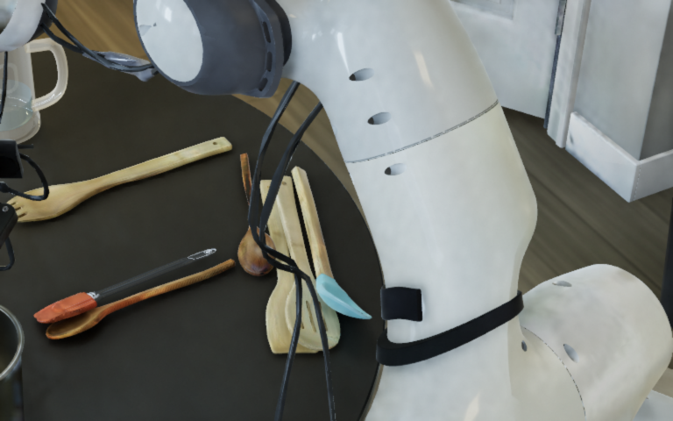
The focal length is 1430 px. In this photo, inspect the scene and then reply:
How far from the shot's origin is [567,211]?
2980 millimetres

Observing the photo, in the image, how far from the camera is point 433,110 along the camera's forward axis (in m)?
0.893

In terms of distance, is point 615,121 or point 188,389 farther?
point 615,121

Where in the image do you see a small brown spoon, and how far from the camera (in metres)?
[70, 329], 1.513 metres

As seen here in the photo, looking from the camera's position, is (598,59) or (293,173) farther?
(598,59)

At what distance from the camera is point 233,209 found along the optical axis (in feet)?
5.585

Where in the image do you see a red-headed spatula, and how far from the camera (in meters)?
[77, 305], 1.529 meters

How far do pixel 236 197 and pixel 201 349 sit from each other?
268 mm

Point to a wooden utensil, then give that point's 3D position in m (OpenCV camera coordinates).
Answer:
(66, 198), at (-0.320, -0.014, 1.694)

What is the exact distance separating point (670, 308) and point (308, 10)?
1901 millimetres

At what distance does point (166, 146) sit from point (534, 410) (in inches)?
38.21

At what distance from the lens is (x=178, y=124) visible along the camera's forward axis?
184.0cm

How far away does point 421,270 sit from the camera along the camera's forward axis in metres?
0.916

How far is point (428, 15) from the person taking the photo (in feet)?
2.950

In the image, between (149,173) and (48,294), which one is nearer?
(48,294)

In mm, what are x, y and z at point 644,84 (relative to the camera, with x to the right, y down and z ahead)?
(620, -253, 2879)

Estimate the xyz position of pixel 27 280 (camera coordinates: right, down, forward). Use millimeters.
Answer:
(-342, 77, 1585)

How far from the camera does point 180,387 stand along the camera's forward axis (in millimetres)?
1462

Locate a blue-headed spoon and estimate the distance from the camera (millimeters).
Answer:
[304,195], 1697 millimeters

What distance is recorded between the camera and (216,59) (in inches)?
35.99

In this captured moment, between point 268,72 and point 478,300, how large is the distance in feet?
0.653
